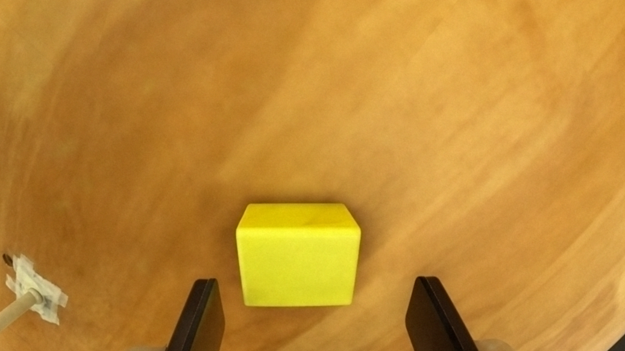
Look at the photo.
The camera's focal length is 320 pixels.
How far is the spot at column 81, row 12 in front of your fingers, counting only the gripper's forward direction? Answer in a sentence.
In the pointing direction, the distance still to close between the jaws and the spot at column 81, row 12 is 1.9 cm.
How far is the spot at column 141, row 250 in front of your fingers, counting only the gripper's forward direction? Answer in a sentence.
In the pointing direction, the distance still to close between the jaws and the spot at column 141, row 250 is 2.2 cm.
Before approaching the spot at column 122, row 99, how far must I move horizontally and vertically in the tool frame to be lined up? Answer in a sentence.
The in-plane displacement from the gripper axis to the spot at column 122, row 99 amounts to 6.6 cm left and 6.2 cm up.
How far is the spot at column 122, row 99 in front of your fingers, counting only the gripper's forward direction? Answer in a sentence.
In the pointing direction, the distance still to close between the jaws and the spot at column 122, row 99 is 2.0 cm.
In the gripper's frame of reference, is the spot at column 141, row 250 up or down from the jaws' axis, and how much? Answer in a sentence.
Viewed through the wrist-mounted camera, the spot at column 141, row 250 is displaced vertically from the gripper's boresight by 0.1 cm up.
